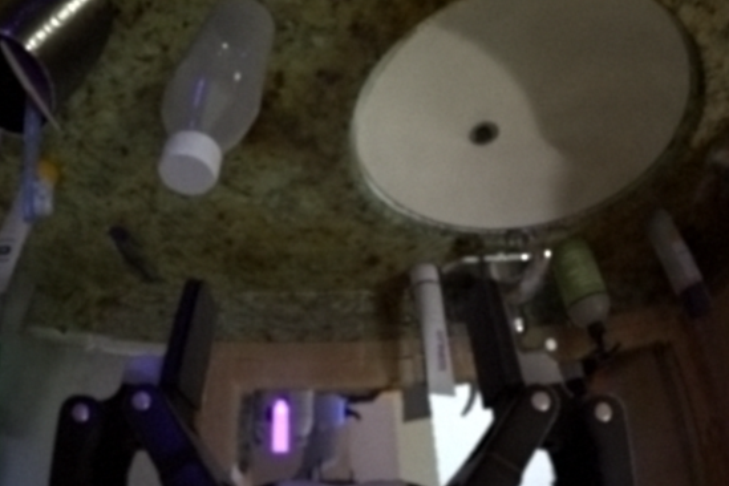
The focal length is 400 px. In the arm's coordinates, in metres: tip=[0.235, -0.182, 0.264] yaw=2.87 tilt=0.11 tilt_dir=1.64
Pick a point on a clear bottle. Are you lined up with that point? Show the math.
Clear bottle: at (223, 86)
Going straight down, the gripper lands at: (330, 17)
Offset right in the image ≈ -0.053 m
Offset up in the image ≈ 0.015 m (as if seen from straight overhead; perspective puts the point's pixel below the landing spot)
Image right, in the arm's axes = (cos(yaw), sin(yaw)) = (cos(2.87), sin(2.87)) = (-0.963, 0.268)
Image up, in the arm's axes = (-sin(yaw), cos(yaw)) = (-0.268, -0.963)
Move = offset right × image right + offset up × image up = -0.053 × (-0.963, 0.268) + 0.015 × (-0.268, -0.963) = (0.047, -0.029) m
Target = tip + move = (0.235, -0.182) + (0.047, -0.029) = (0.282, -0.211) m
Distance to move = √(0.047² + (-0.029)²) = 0.055 m
Lined up (within 0.02 m)? 0.055 ≥ 0.02, so no
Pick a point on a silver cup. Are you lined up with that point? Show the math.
Silver cup: at (71, 51)
Going straight down, the gripper lands at: (330, 17)
Offset right in the image ≈ -0.155 m
Offset up in the image ≈ 0.032 m (as if seen from straight overhead; perspective puts the point's pixel below the landing spot)
Image right, in the arm's axes = (cos(yaw), sin(yaw)) = (cos(2.87), sin(2.87)) = (-0.963, 0.268)
Image up, in the arm's axes = (-sin(yaw), cos(yaw)) = (-0.268, -0.963)
Move = offset right × image right + offset up × image up = -0.155 × (-0.963, 0.268) + 0.032 × (-0.268, -0.963) = (0.141, -0.072) m
Target = tip + move = (0.235, -0.182) + (0.141, -0.072) = (0.376, -0.254) m
Distance to move = √(0.141² + (-0.072)²) = 0.158 m
Lined up (within 0.02 m)? 0.158 ≥ 0.02, so no
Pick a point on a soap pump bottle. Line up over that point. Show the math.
Soap pump bottle: at (580, 308)
Going straight down, the gripper lands at: (330, 17)
Offset right in the image ≈ 0.310 m
Offset up in the image ≈ -0.303 m
Image right, in the arm's axes = (cos(yaw), sin(yaw)) = (cos(2.87), sin(2.87)) = (-0.963, 0.268)
Image up, in the arm's axes = (-sin(yaw), cos(yaw)) = (-0.268, -0.963)
Move = offset right × image right + offset up × image up = 0.310 × (-0.963, 0.268) + (-0.303) × (-0.268, -0.963) = (-0.217, 0.375) m
Target = tip + move = (0.235, -0.182) + (-0.217, 0.375) = (0.018, 0.193) m
Distance to move = √((-0.217)² + 0.375²) = 0.433 m
Already lined up (within 0.02 m)? 0.433 ≥ 0.02, so no
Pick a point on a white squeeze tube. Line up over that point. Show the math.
White squeeze tube: at (7, 252)
Going straight down, the gripper lands at: (330, 17)
Offset right in the image ≈ -0.306 m
Offset up in the image ≈ -0.128 m
Image right, in the arm's axes = (cos(yaw), sin(yaw)) = (cos(2.87), sin(2.87)) = (-0.963, 0.268)
Image up, in the arm's axes = (-sin(yaw), cos(yaw)) = (-0.268, -0.963)
Move = offset right × image right + offset up × image up = -0.306 × (-0.963, 0.268) + (-0.128) × (-0.268, -0.963) = (0.329, 0.041) m
Target = tip + move = (0.235, -0.182) + (0.329, 0.041) = (0.564, -0.141) m
Distance to move = √(0.329² + 0.041²) = 0.332 m
Already lined up (within 0.02 m)? 0.332 ≥ 0.02, so no
